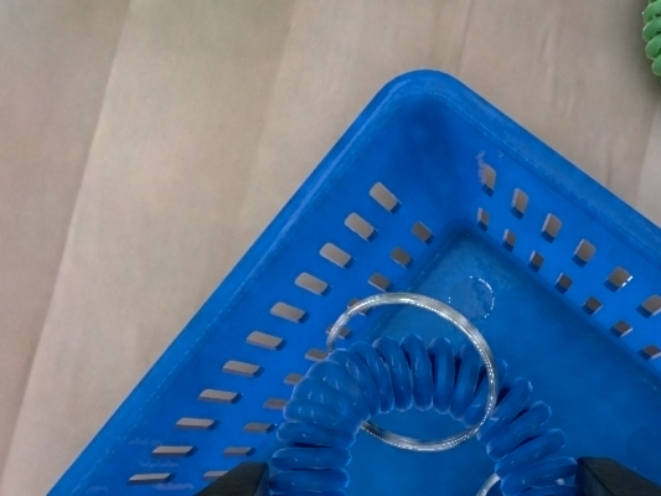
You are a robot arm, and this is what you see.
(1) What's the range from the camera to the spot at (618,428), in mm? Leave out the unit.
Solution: 162
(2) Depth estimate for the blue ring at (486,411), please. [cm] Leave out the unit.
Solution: 10.1
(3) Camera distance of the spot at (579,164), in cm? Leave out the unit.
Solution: 17.5
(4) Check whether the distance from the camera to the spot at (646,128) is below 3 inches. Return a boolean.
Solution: False
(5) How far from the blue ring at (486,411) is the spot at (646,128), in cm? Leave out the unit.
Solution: 10.0
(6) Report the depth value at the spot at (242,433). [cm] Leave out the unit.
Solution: 16.6
